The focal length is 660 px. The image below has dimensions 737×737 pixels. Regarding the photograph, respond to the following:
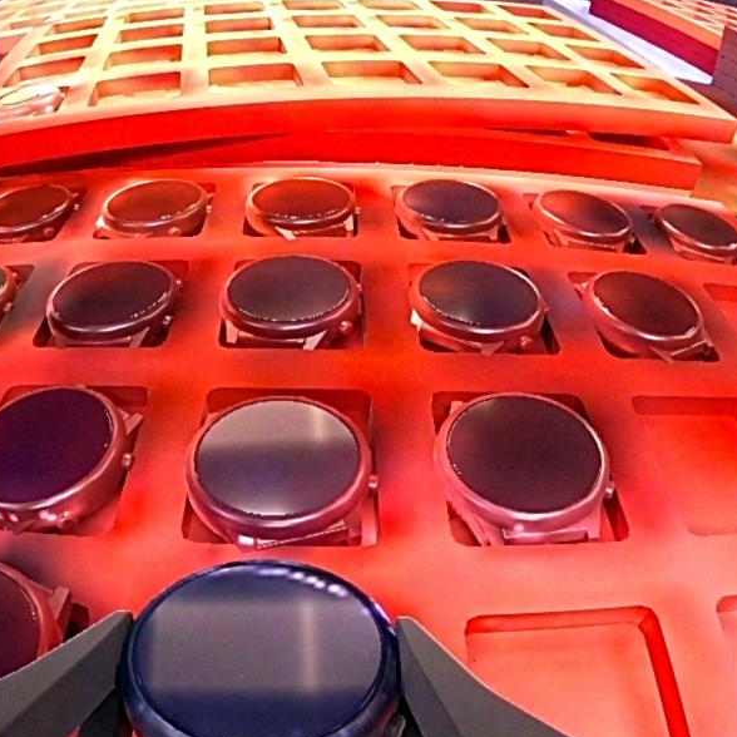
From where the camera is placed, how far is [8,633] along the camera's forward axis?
0.120m

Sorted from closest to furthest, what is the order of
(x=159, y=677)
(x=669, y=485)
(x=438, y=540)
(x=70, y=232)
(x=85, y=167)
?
(x=159, y=677)
(x=438, y=540)
(x=669, y=485)
(x=70, y=232)
(x=85, y=167)

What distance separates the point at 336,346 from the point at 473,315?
49 millimetres

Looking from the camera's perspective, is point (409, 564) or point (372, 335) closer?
point (409, 564)

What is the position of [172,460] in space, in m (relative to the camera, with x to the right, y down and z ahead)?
(-0.054, 0.025, 0.174)

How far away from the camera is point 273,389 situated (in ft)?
0.657

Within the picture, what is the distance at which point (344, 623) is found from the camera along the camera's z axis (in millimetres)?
106

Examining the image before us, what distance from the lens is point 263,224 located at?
0.917 ft

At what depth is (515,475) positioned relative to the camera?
0.171 meters

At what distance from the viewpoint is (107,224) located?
0.276 metres

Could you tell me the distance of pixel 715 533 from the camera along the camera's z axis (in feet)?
0.577

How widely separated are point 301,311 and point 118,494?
0.284ft

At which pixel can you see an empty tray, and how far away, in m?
(336,77), 0.381 m

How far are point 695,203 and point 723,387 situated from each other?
0.177 meters

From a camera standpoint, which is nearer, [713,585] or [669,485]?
[713,585]

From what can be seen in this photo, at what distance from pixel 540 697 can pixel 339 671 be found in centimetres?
6.6

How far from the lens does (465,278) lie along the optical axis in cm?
24.5

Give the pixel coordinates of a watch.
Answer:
[538, 458]

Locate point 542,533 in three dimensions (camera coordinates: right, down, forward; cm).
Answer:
(4.5, 4.2, 16.2)
